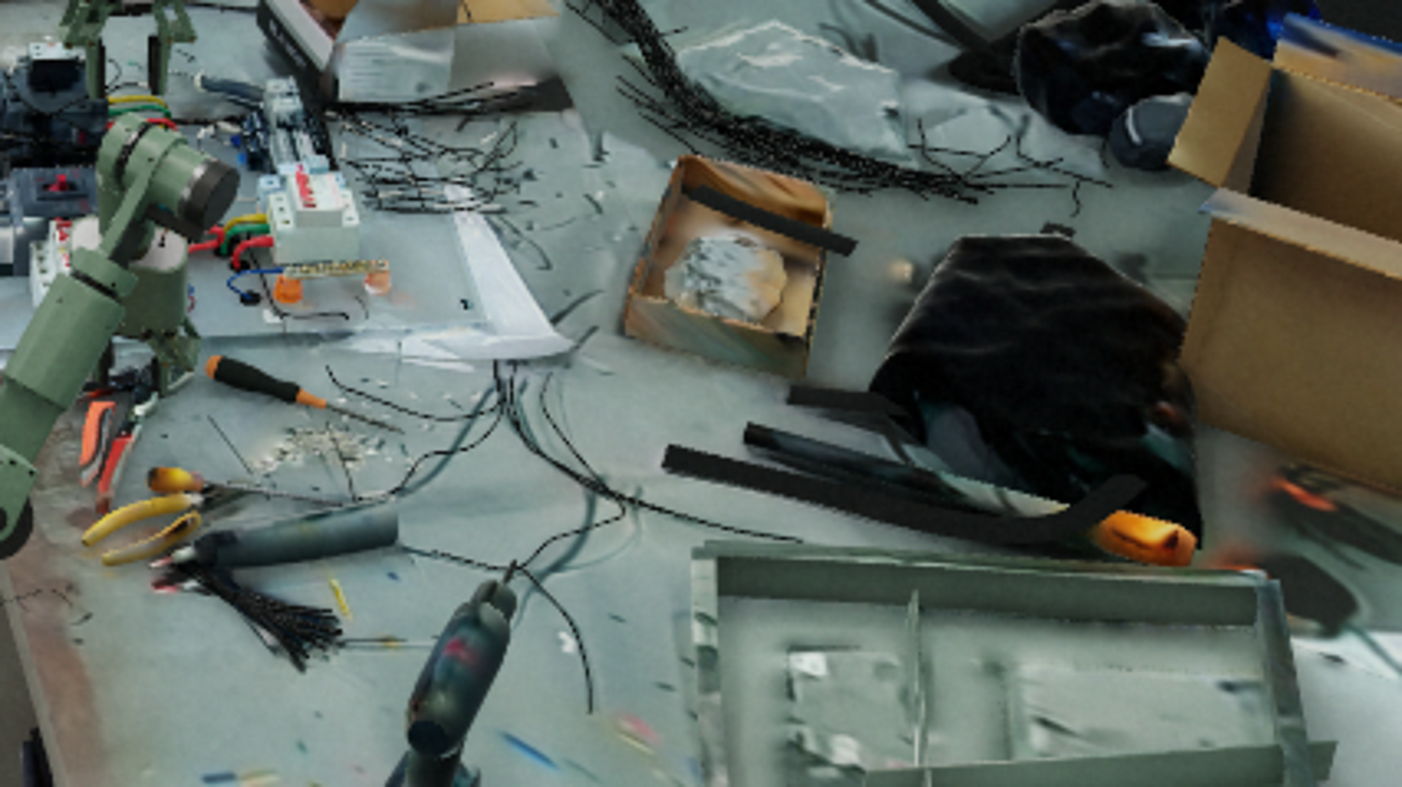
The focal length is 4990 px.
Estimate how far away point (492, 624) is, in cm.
386.8
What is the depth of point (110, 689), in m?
4.07
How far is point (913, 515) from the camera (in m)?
4.33
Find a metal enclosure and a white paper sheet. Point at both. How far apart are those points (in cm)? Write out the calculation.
Metal enclosure: at (985, 749), depth ~ 409.5 cm
White paper sheet: at (498, 337), depth ~ 448.3 cm
Gap across the image ~ 52.5 cm
Depth gap = 448.3 - 409.5 = 38.8 cm
Distance = sqrt(gap across the image**2 + depth gap**2) = sqrt(52.5**2 + 38.8**2) = 65.3 cm
